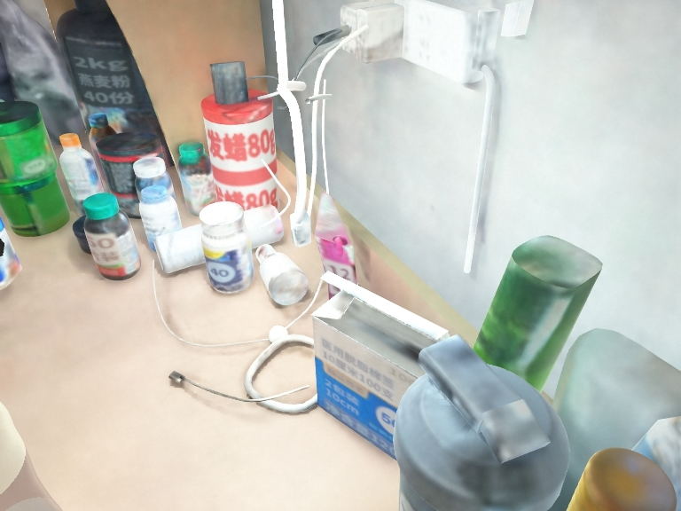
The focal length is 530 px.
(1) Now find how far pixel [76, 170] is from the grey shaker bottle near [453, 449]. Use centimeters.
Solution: My estimate is 71 cm.
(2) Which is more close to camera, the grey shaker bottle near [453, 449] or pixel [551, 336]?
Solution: The grey shaker bottle near [453, 449], I think.
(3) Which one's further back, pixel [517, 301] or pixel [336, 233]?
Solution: My answer is pixel [336, 233].
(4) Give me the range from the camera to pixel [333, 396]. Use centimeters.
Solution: The camera is 51 cm from pixel [333, 396].
